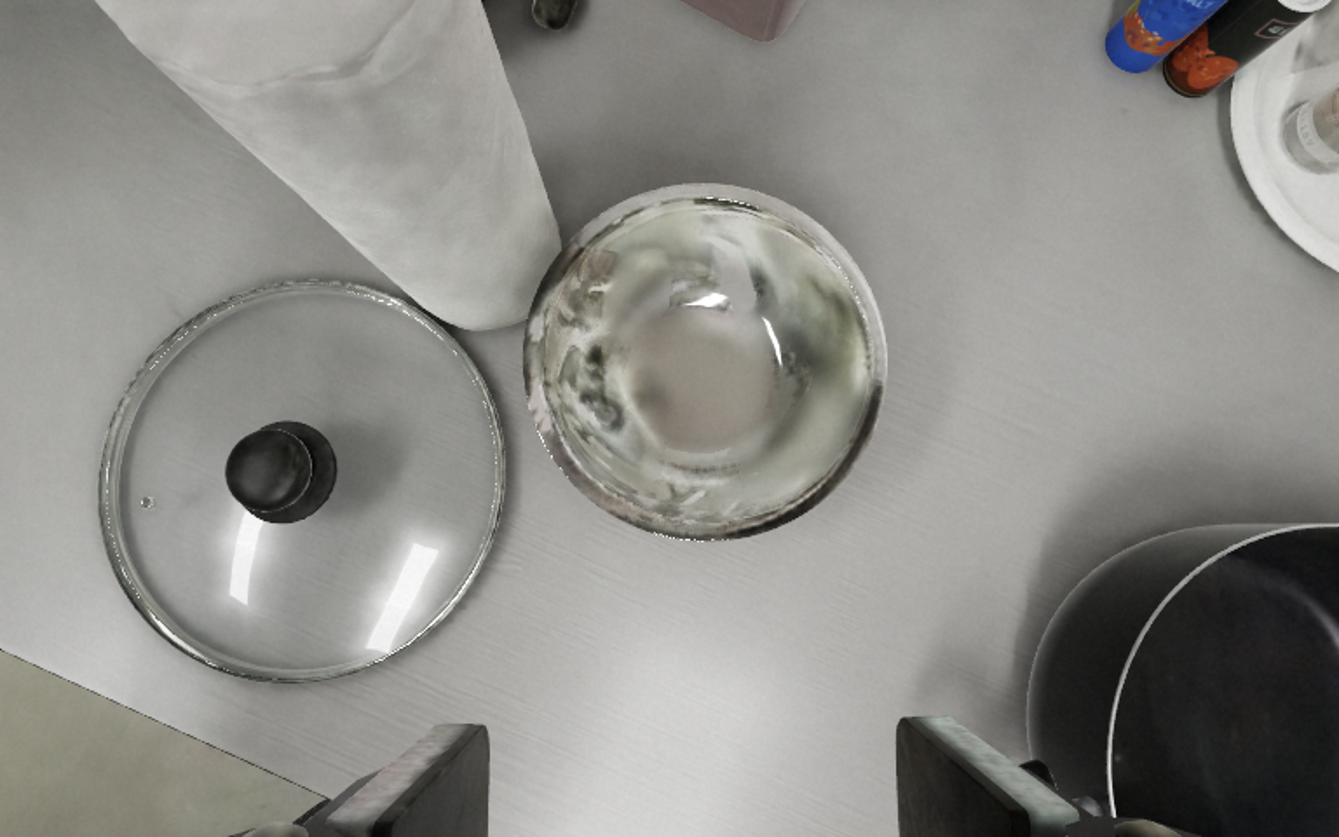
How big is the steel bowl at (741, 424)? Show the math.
Physical size ~ 19.8 cm
Edges: (523, 362), (887, 362)
Size in the image = 887 - 523 = 364 px
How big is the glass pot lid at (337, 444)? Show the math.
Physical size ~ 24.4 cm
Edges: (153, 629), (448, 334)
Size in the image = sqrt((448 - 153)**2 + (629 - 334)**2) = 417 px
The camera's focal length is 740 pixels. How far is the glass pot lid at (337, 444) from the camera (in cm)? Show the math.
Distance from the camera = focal length * physical size / size in the image = 740 * 24.4 / 417 = 43.3 cm
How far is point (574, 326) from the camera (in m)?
0.444
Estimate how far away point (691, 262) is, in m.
0.466
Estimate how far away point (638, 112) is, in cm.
50.2
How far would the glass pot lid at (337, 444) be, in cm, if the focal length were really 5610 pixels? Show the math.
Distance from the camera = focal length * physical size / size in the image = 5610 * 24.4 / 417 = 328.3 cm
